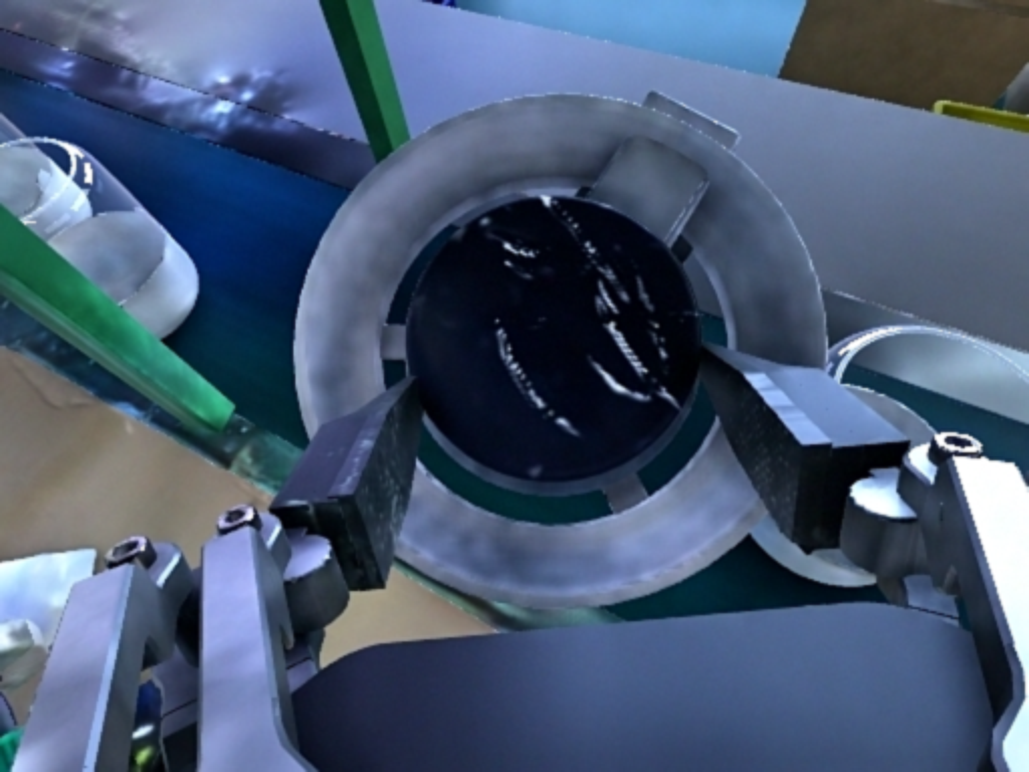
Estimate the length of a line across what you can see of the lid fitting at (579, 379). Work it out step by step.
Physical size ≈ 13.2 cm
Endpoints: (427, 129), (697, 571)
Size in the image = sqrt((697 - 427)^2 + (571 - 129)^2) = 518 px
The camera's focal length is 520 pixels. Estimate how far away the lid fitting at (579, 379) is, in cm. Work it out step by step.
Depth = focal length * physical size / size in the image = 520 * 13.2 / 518 = 13.3 cm
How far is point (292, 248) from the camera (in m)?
0.71
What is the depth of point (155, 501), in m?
0.54
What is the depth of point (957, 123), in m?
0.72
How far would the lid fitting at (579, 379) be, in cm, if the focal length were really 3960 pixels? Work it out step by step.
Depth = focal length * physical size / size in the image = 3960 * 13.2 / 518 = 100.9 cm
